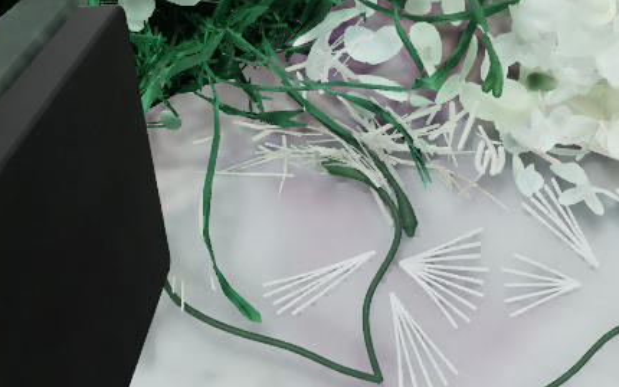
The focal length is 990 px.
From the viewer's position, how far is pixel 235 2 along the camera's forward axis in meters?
0.24

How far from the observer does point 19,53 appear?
6.2cm

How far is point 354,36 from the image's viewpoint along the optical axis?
0.816 ft

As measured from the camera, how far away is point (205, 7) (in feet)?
0.85

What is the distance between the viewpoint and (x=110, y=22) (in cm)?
6.9

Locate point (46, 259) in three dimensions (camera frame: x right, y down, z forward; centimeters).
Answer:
(-1.4, 0.4, 5.5)

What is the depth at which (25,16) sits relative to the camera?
68 millimetres

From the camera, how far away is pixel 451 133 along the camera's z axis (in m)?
0.25

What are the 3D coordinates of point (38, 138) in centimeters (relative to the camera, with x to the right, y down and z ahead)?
(-1.4, -0.3, 5.5)

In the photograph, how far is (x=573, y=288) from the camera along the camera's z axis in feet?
0.76

